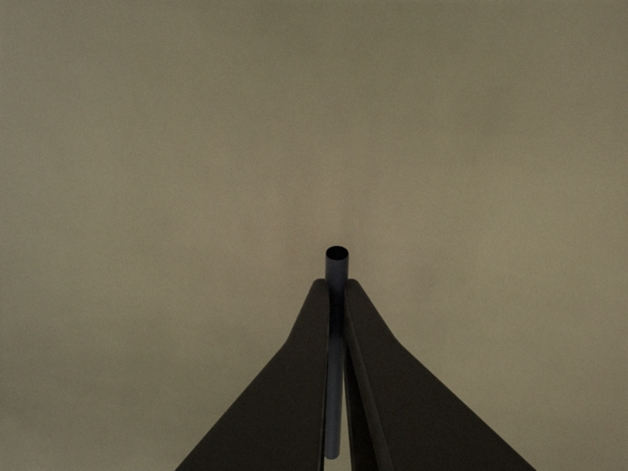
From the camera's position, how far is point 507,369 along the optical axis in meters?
0.23

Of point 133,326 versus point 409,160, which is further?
point 133,326

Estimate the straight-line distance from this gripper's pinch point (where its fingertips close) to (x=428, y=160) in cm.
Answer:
6.0

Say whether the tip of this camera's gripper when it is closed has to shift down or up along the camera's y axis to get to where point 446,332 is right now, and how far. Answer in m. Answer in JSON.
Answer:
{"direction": "down", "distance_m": 0.023}

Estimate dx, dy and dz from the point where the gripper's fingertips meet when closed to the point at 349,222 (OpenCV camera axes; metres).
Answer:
(0.007, -0.020, 0.048)

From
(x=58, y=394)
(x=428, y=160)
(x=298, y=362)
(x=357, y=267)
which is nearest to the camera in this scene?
(x=298, y=362)

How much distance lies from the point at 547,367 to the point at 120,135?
191 mm

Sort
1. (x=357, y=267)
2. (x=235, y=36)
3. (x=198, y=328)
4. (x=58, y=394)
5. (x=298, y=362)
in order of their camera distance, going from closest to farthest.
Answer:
(x=298, y=362), (x=235, y=36), (x=357, y=267), (x=198, y=328), (x=58, y=394)

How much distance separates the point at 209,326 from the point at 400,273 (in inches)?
3.10

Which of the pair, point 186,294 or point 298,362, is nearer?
point 298,362

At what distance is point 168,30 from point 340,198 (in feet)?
0.24

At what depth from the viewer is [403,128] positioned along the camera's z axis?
0.17 m

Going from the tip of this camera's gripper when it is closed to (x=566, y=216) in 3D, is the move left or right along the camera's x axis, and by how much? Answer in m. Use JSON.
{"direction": "right", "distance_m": 0.080}

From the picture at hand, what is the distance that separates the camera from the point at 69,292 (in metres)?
0.21

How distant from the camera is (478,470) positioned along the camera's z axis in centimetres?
7.0

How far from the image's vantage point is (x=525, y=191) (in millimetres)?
181

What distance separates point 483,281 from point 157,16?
141mm

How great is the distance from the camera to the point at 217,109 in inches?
6.47

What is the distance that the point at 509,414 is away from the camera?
25.4 centimetres

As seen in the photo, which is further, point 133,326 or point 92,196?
point 133,326

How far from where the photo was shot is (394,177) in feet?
0.58

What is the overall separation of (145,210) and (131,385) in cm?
9.6

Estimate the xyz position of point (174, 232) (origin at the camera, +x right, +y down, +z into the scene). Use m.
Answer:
(-0.048, -0.001, 0.192)

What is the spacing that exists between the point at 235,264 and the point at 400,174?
2.67 inches

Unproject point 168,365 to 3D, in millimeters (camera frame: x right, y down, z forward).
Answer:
(-62, 55, 235)

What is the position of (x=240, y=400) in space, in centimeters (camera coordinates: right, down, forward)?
(-1.1, 2.5, 8.6)

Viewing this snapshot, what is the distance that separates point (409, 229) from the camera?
0.625 feet
